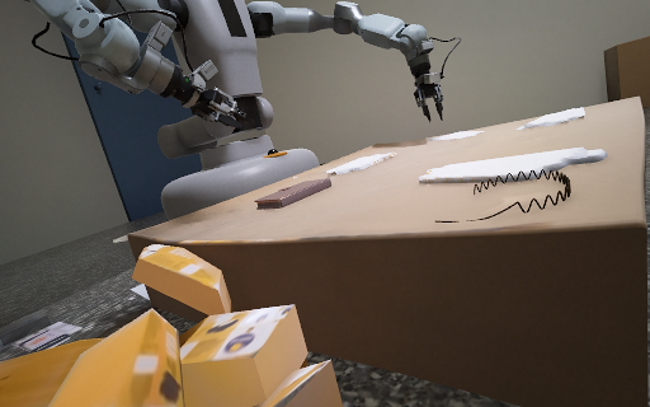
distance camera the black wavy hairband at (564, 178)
36.7cm.

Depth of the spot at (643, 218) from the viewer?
23.6cm.

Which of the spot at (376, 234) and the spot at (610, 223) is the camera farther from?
The spot at (376, 234).

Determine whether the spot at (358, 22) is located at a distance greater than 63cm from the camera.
Yes.

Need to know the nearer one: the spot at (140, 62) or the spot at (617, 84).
The spot at (140, 62).

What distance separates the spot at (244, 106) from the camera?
124.8cm.

